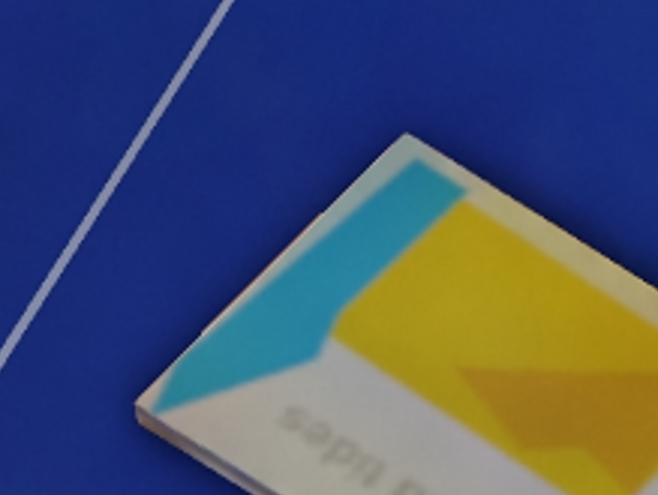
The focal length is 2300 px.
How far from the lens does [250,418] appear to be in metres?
0.755

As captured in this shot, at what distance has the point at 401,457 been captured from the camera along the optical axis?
744 millimetres

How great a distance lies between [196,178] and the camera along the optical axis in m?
0.827

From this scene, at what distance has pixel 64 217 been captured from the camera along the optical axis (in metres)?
0.819

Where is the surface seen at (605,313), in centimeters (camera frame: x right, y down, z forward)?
(9.3, 2.2, 77.2)

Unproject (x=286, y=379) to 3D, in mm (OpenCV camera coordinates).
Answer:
(-14, 44, 763)

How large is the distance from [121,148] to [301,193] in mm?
69

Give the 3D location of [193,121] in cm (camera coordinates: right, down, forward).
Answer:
(-4.9, -4.6, 84.2)

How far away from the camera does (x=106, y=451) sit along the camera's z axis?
76.4 centimetres

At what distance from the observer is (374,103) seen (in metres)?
0.843

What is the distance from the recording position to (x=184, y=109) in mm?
845

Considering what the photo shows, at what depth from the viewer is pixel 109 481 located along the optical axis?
758 mm

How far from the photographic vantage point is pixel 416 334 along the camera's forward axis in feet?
2.528

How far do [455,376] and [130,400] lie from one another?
0.110 m
